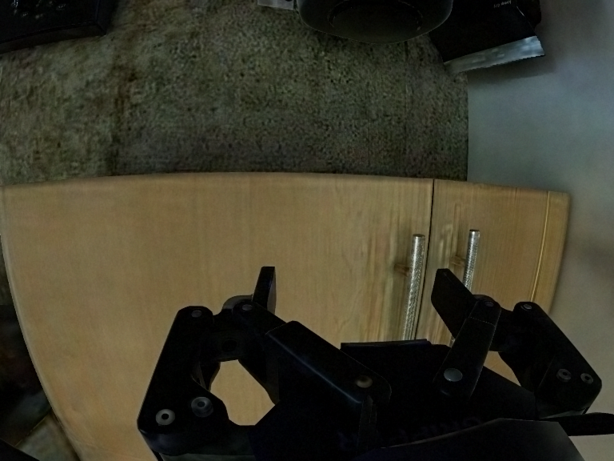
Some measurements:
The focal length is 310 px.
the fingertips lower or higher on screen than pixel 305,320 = higher
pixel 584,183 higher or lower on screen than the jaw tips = higher
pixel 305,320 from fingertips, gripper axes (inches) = 1.1 left; 3.5 down; 3.1 forward
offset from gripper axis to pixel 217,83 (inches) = 7.0 left; 6.4 up
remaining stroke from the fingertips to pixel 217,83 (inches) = 14.6
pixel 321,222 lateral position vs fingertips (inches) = 0.6 left
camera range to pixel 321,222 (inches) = 10.2
